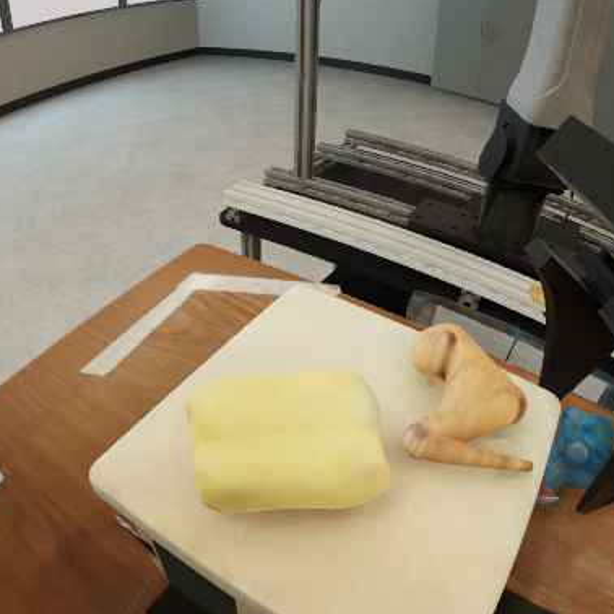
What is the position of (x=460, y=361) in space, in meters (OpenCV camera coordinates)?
(0.061, 0.020, 0.194)

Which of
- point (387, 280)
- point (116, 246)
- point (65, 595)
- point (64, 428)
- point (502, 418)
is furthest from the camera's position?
point (116, 246)

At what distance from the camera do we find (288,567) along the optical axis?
0.142 meters

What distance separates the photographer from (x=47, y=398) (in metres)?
0.319

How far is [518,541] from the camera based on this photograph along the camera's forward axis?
0.153m

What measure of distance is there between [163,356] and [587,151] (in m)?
0.304

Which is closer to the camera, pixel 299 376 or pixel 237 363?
pixel 299 376

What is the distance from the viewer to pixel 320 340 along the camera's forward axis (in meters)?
0.230

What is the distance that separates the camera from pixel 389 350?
0.748ft

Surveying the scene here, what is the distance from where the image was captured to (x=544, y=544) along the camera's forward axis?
254 millimetres

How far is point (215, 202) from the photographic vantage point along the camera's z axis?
2081 mm

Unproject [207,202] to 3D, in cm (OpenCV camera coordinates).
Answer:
(-41.3, -45.1, 208.0)

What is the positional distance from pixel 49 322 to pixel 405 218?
123.7cm

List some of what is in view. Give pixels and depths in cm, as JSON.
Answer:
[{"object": "toy chicken wing", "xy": [476, 403], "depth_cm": 17.9}]

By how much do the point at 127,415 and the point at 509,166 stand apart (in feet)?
1.235

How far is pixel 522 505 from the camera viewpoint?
0.165m

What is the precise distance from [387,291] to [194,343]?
1.497 ft

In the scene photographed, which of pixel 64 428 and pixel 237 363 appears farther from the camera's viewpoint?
pixel 64 428
